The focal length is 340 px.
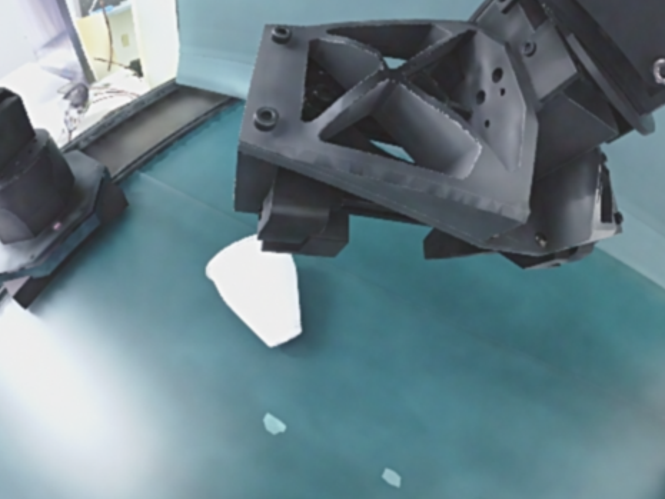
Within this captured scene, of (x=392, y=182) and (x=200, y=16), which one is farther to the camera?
(x=200, y=16)

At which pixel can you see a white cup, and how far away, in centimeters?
(268, 312), 25.5 centimeters

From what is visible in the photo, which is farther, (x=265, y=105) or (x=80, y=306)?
(x=80, y=306)

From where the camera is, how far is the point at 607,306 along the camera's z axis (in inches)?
13.15

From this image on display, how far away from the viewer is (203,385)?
254 mm

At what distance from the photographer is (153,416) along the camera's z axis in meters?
0.230

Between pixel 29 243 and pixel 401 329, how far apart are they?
0.408m

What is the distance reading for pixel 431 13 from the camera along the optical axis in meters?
0.335

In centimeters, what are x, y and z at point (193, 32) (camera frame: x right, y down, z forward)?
(-26.0, -40.3, 50.5)

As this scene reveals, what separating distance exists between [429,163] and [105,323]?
329 mm

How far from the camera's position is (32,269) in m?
0.257

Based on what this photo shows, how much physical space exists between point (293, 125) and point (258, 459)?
0.805ft

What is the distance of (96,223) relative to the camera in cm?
31.6

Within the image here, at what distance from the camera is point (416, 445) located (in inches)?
9.27

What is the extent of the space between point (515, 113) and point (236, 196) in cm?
7.2

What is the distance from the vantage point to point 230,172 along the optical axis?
42.6cm

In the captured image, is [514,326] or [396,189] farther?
[514,326]

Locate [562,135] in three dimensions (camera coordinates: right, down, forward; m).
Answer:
(0.058, -0.029, 0.068)
